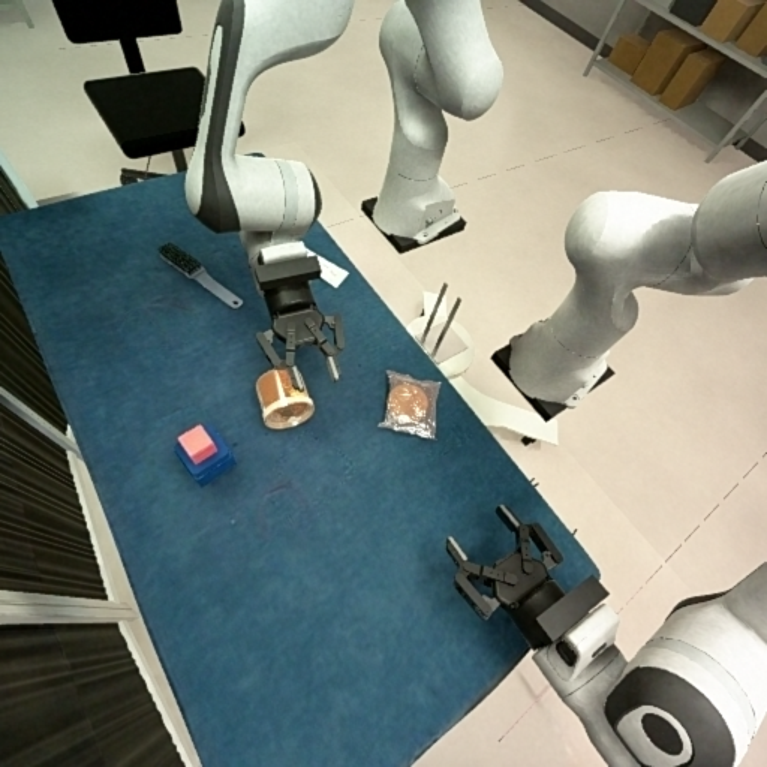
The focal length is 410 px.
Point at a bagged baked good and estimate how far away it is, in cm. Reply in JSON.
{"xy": [405, 399], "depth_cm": 75.1}
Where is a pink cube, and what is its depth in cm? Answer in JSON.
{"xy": [195, 450], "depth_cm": 58.7}
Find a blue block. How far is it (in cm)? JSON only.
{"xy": [214, 466], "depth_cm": 62.8}
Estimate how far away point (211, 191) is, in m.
0.514
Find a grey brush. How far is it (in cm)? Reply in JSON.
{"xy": [180, 258], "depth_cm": 83.2}
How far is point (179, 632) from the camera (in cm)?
55.3
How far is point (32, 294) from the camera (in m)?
0.767
